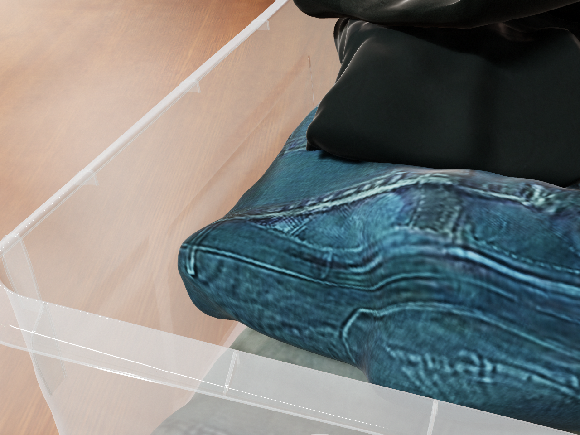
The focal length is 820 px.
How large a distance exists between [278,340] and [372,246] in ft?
0.216

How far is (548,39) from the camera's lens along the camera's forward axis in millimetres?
344

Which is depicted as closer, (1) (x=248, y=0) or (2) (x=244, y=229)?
(2) (x=244, y=229)

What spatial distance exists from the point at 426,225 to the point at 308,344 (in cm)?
7.4

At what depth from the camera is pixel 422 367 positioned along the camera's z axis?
0.881ft

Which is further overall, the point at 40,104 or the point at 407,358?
the point at 40,104

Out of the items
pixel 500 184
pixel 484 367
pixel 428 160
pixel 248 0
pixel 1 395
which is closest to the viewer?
pixel 484 367

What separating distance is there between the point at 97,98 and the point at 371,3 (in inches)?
13.54

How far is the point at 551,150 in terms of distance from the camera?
307 mm

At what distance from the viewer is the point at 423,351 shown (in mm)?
269

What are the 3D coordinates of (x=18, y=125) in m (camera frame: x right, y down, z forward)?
(-0.202, -0.069, 0.609)

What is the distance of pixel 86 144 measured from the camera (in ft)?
1.915

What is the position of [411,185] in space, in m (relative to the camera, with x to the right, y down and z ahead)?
(0.042, -0.011, 0.285)

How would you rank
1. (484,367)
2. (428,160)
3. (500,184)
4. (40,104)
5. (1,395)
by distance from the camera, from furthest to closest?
1. (40,104)
2. (1,395)
3. (428,160)
4. (500,184)
5. (484,367)

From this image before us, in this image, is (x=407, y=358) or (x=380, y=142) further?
(x=380, y=142)

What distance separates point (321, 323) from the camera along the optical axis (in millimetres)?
305

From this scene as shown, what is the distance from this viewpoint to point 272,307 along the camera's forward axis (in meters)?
0.310

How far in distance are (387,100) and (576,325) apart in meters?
0.114

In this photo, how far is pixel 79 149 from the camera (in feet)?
1.895

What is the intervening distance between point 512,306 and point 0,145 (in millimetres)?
433

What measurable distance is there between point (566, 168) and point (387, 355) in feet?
0.325

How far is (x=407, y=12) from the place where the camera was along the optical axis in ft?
1.085

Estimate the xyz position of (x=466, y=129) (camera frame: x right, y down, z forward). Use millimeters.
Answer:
(68, -34, 313)
